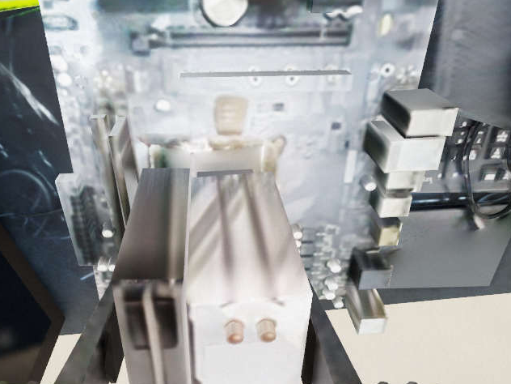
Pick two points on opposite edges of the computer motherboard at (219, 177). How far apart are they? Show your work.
True span: about 21.0 cm
Opposite edges: (55, 179), (424, 175)
Apparent span = sqrt((424 - 55)^2 + (179 - 175)^2) = 369 px
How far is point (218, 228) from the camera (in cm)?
16.2
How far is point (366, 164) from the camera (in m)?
0.239
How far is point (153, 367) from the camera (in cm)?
15.0
